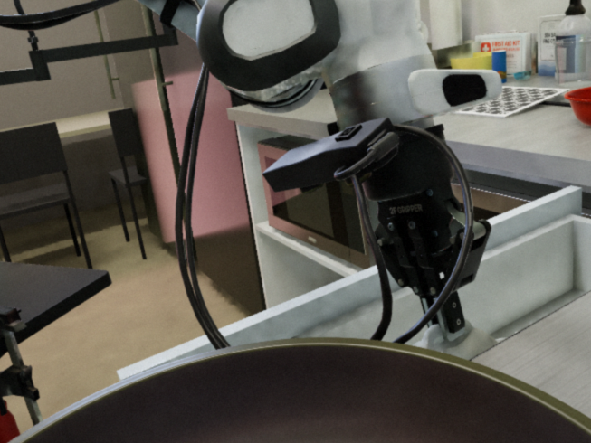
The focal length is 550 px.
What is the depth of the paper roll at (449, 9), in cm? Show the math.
Actual size ≈ 10.1 cm
Opposite edges: (429, 11), (461, 9)
Size in the image = √((461 − 429)² + (11 − 9)²) = 32 px
Depth = focal length × actual size / size in the image = 550 × 10.1 / 32 = 173.6 cm
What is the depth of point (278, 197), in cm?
175.2
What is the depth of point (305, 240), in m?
1.672
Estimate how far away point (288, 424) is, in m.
0.314
